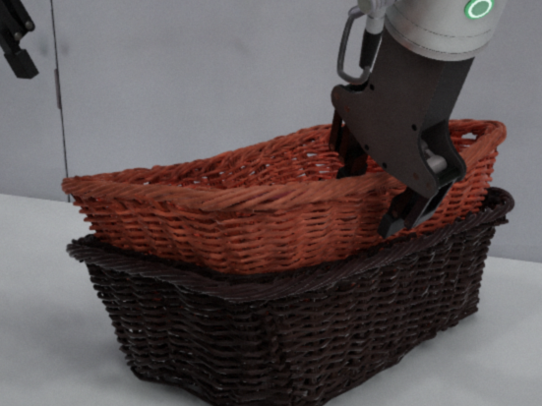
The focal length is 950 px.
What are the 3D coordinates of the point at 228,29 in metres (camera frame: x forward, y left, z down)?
(0.967, 0.043, -0.177)

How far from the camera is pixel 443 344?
68.2 cm

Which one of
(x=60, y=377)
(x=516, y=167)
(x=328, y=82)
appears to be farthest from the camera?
(x=328, y=82)

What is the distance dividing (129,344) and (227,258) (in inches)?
5.20

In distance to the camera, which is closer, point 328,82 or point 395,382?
point 395,382

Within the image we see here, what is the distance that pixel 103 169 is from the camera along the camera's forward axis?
1.090 m

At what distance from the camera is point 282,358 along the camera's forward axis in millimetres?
562

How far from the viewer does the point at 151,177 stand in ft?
2.272

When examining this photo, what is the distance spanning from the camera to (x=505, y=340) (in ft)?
2.245

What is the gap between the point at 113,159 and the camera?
1.080 meters

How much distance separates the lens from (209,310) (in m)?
0.552

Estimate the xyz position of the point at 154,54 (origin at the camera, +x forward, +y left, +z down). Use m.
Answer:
(1.021, 0.125, -0.160)

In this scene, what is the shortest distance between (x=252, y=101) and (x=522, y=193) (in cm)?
29.1

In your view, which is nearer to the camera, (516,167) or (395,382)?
(395,382)

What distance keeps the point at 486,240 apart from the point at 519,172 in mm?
163

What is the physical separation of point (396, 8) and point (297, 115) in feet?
1.609

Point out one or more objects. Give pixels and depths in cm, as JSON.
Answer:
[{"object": "dark brown basket", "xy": [426, 296], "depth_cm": 65.8}]

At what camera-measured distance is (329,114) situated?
3.050ft
